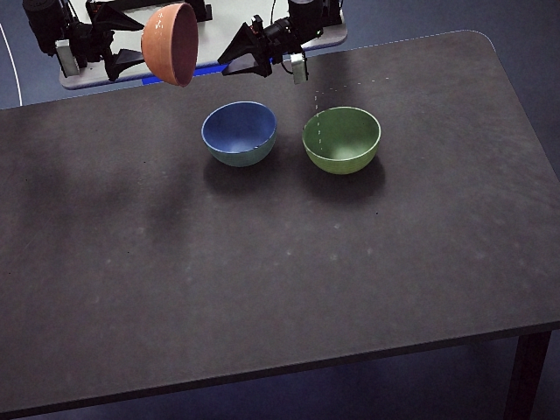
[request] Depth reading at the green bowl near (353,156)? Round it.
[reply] Roughly 1.5 meters.
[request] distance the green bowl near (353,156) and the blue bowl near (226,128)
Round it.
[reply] The distance is about 0.3 meters.
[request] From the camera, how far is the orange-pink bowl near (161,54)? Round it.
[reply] About 1.3 meters.
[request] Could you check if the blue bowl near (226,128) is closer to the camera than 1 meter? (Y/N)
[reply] N
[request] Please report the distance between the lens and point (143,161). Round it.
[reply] The depth is 1.5 meters.
